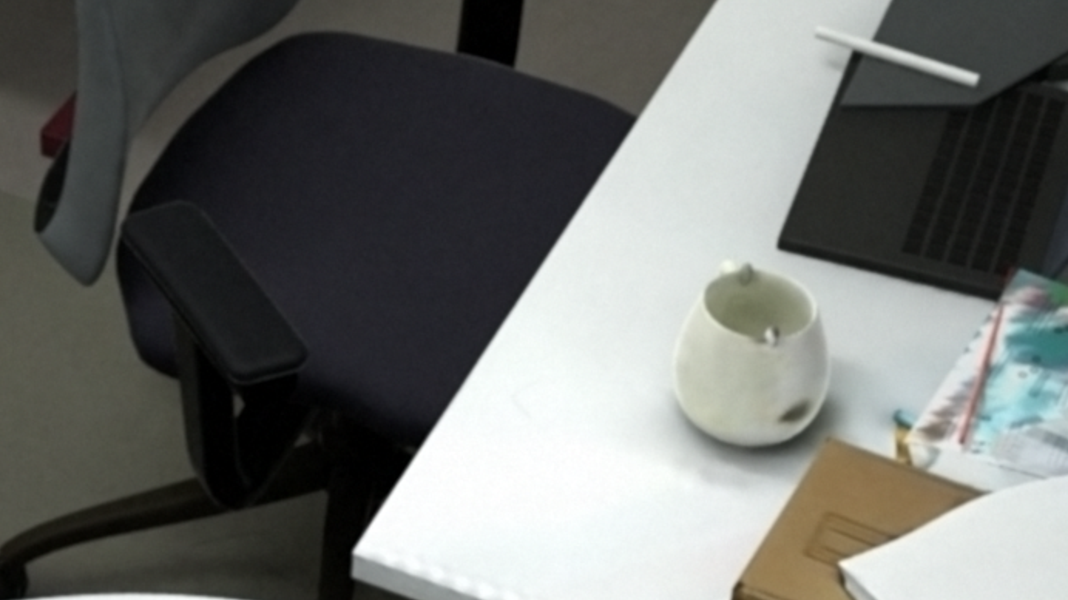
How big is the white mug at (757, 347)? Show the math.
Actual span ≈ 13.4 cm
Edge pixels: (727, 440), (782, 274)
Apparent span = √((782 − 727)² + (440 − 274)²) = 175 px
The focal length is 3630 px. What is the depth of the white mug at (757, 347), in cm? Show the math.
Depth = focal length × actual span / apparent span = 3630 × 13.4 / 175 = 278.0 cm
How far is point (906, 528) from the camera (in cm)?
260.1
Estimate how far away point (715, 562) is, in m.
2.68
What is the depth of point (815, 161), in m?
2.99
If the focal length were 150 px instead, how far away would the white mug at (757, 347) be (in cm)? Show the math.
Depth = focal length × actual span / apparent span = 150 × 13.4 / 175 = 11.5 cm
